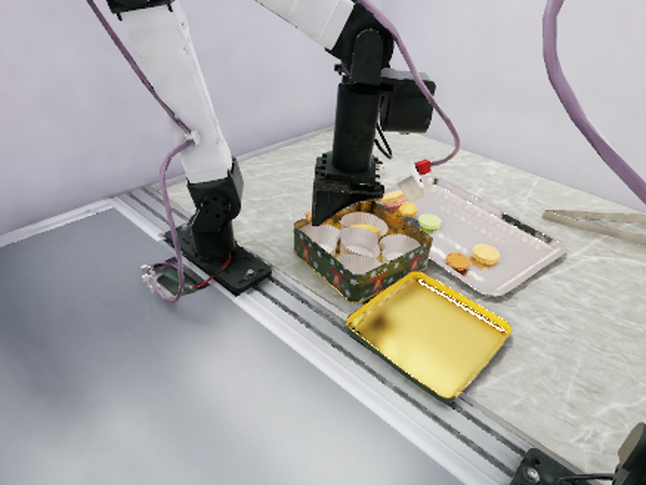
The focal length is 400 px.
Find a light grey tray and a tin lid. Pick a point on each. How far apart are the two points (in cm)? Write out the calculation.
Light grey tray: pixel (445, 198), depth ≈ 86.4 cm
Tin lid: pixel (413, 337), depth ≈ 55.4 cm
Difference in the image plane ≈ 28.8 cm
Depth difference = 86.4 - 55.4 = 31.0 cm
Straight-line distance = √(difference in the image plane² + depth difference²) = √(28.8² + 31.0²) = 42.3 cm
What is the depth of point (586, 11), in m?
0.797
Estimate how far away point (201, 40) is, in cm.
76.1
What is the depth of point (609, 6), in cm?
77.1
